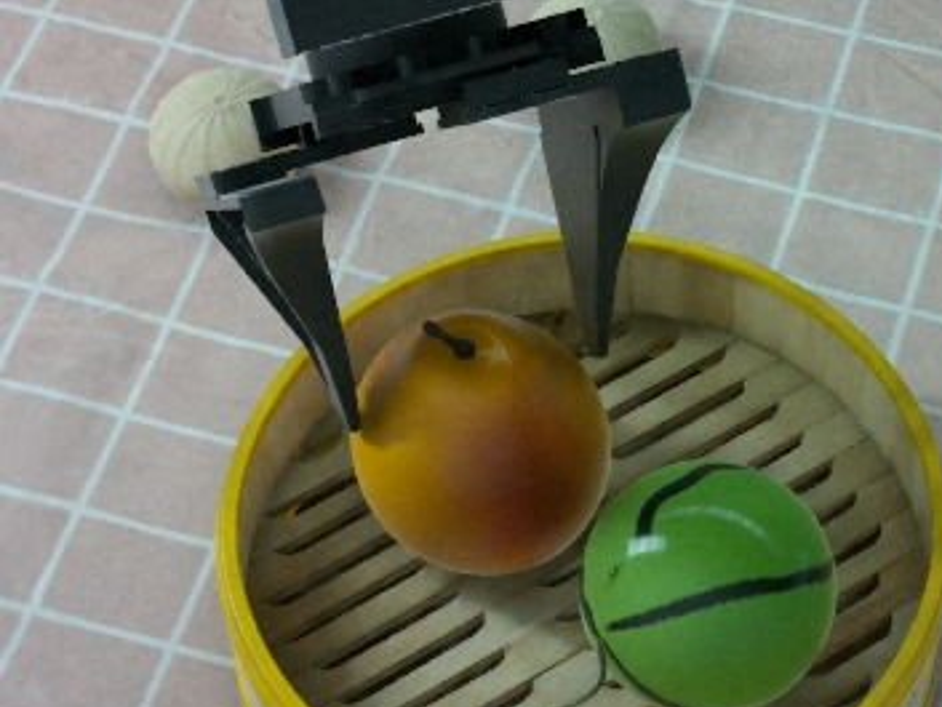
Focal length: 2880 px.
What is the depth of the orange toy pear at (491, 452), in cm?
86.7
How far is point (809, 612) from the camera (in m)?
0.822
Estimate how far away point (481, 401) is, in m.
0.825
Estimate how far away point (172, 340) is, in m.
0.971
